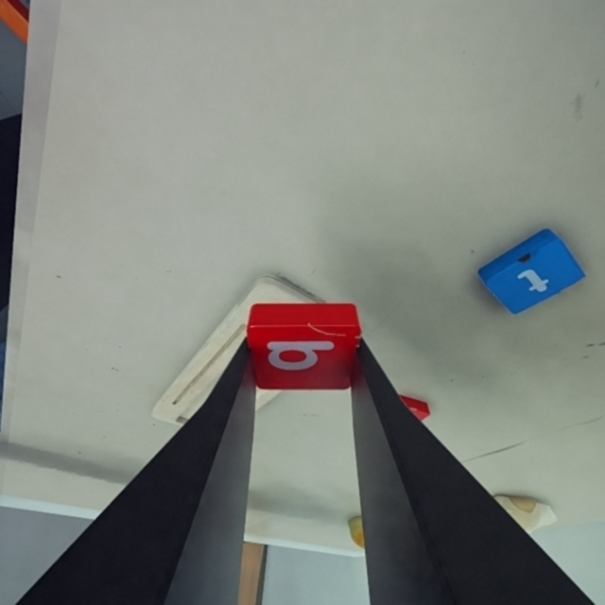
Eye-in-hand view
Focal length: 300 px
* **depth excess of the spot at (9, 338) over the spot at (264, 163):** 7.4cm
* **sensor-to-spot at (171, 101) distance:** 9.8cm
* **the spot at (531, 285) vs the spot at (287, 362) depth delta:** 4.6cm
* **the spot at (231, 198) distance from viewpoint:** 12.0cm
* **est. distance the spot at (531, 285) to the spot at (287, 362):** 12.1cm
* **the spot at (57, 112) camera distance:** 10.1cm
